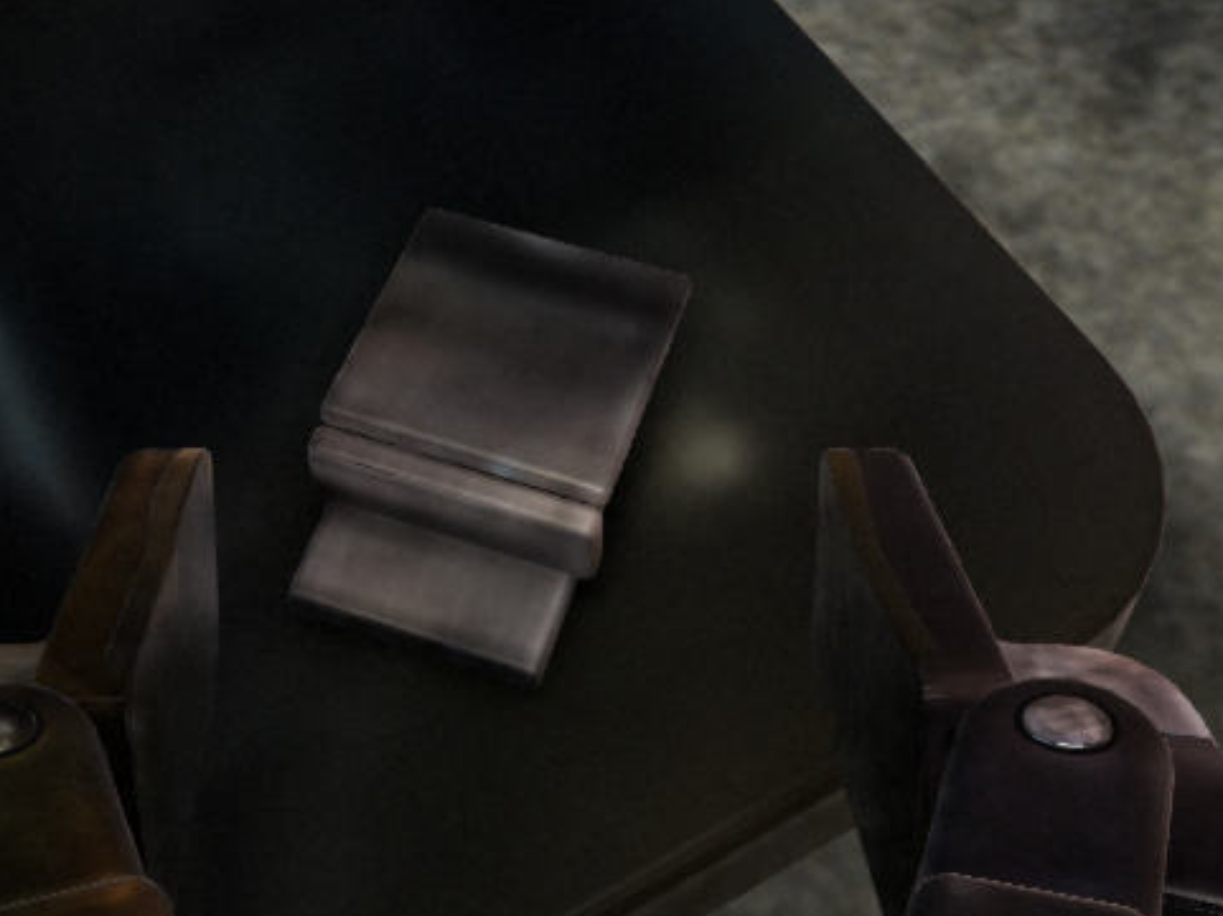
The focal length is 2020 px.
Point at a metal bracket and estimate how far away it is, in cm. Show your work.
Position in the image: (484, 375)
Edge pixels: (406, 648), (543, 237)
Size in the image = √((543 − 406)² + (648 − 237)²) = 433 px
Real size ≈ 4.9 cm
Depth = focal length × real size / size in the image = 2020 × 4.9 / 433 = 22.9 cm
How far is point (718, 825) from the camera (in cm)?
19.9
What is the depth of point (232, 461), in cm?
22.7
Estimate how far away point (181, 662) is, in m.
0.150
